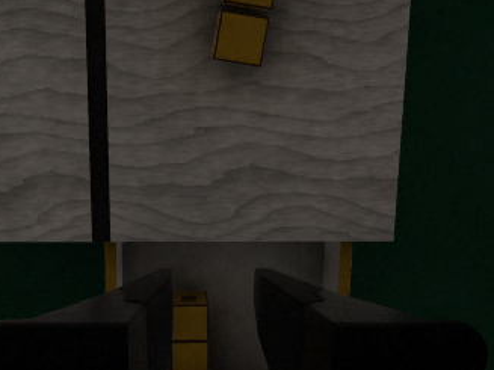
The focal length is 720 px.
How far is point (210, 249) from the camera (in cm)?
27.0
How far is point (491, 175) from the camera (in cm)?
32.3
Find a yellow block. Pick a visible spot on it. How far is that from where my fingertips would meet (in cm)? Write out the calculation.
Where the fingertips would meet: at (213, 277), depth: about 20.6 cm
Yellow block: at (186, 364), depth: about 26.5 cm
Forward = object depth - fingertip depth = 26.5 - 20.6 = 5.9 cm
Right of the fingertips: about -0.7 cm
Down from the fingertips: about 3.8 cm
Distance = sqrt(forward^2 + right^2 + down^2) = sqrt(5.9^2 + (-0.7)^2 + 3.8^2) = 7.1 cm
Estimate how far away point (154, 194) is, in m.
0.230
